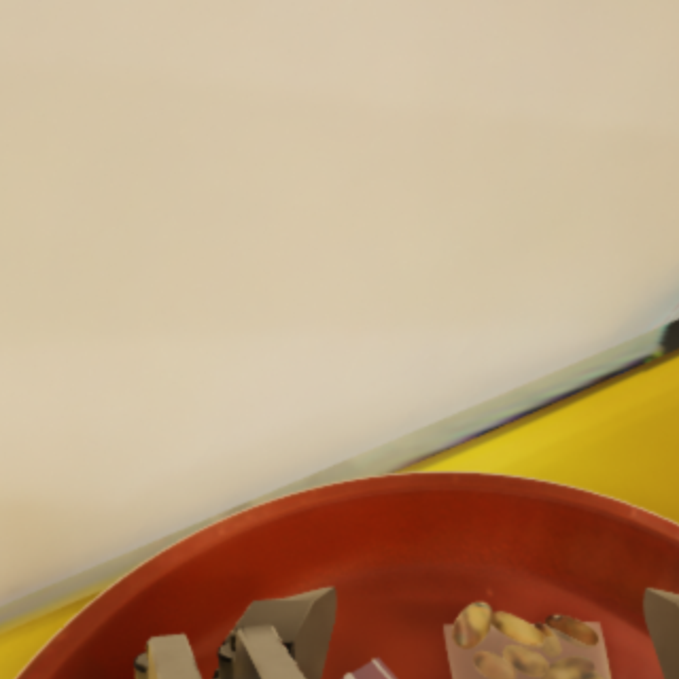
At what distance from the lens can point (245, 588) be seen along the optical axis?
306 mm

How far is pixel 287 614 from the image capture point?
0.182 meters

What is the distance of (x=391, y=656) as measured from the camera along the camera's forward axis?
0.291 metres

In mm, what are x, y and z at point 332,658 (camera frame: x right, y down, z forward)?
(-3, 99, 293)

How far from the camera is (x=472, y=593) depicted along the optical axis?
1.011 feet

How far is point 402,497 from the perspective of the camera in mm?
312

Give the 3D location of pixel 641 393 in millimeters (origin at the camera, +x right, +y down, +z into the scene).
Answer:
(123, 22, 386)

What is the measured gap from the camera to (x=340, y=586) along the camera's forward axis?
1.032 ft

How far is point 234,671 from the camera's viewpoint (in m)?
0.155

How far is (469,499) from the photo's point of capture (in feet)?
1.018

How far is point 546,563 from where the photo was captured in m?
0.307

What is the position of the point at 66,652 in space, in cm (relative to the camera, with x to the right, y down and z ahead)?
(-7.6, 8.8, 27.2)

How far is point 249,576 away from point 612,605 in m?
0.117
